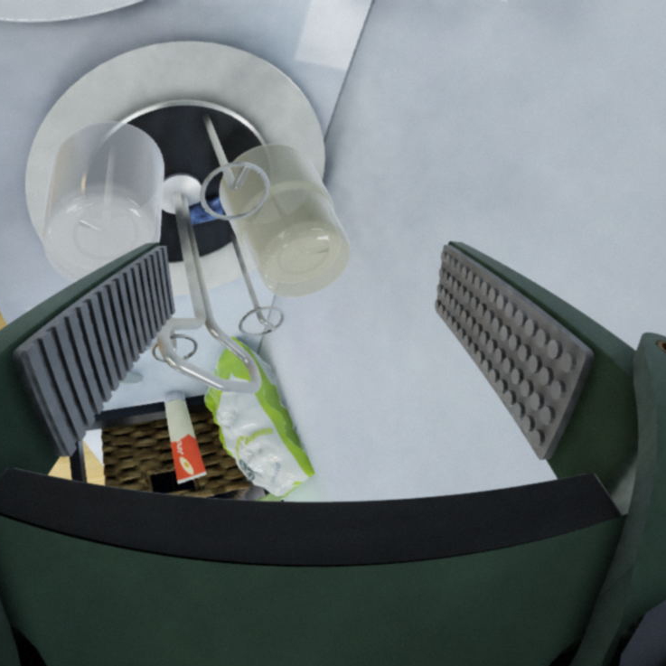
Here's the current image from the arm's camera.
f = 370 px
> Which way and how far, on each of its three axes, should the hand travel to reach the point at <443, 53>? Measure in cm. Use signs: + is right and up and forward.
8.9, 11.8, 12.6
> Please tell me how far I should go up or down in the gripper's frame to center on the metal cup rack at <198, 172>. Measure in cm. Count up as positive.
2.9
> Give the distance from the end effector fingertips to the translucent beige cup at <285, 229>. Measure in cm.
11.7
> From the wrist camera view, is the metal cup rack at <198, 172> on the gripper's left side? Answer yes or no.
Yes.
